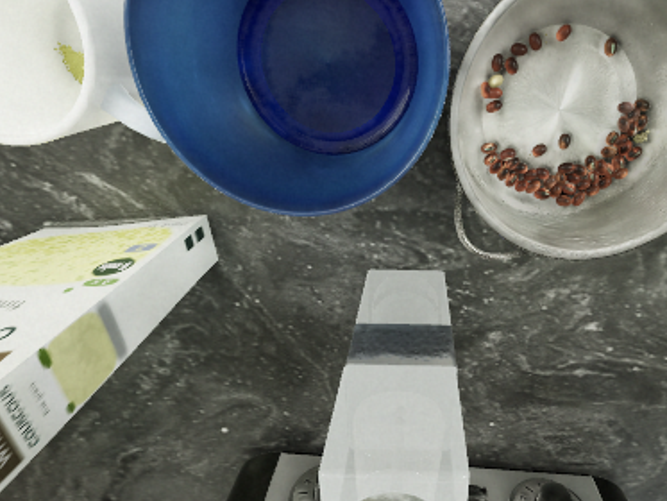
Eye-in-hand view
How far is the spot at <369, 335> from the spot at <440, 194>, in mm? 94mm
What's the distance from my viewpoint to the spot at <523, 498>, in mm? 269mm
How far from the camera would you say the spot at <440, 194> is, in mm? 249mm
What's the distance from my viewpoint to the spot at <256, 378>, in mm? 318mm
Check which of the spot at <278, 231> and the spot at <369, 335> is farther from the camera. The spot at <278, 231>
How far from the camera would you say the spot at <490, 83> is, in mm? 217mm
What is the depth value of the spot at <238, 251>, in mm? 284mm
